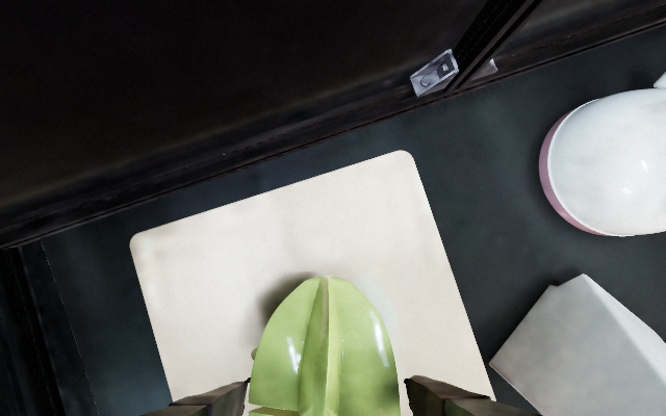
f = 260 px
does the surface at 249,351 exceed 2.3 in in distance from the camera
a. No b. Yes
b.
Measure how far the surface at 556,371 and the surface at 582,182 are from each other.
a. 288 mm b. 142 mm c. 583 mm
b.
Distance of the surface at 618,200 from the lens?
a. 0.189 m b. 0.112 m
a.
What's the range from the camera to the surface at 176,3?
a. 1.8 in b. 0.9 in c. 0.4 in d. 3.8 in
d.
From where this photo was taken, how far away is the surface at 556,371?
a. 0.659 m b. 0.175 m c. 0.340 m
b.
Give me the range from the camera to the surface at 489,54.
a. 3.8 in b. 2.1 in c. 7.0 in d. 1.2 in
c.
